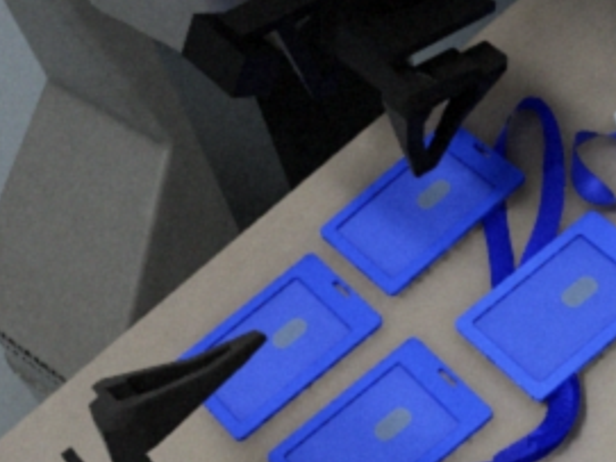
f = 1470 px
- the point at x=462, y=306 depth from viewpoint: 0.8 m
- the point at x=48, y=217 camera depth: 1.4 m
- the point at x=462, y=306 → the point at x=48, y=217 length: 0.6 m
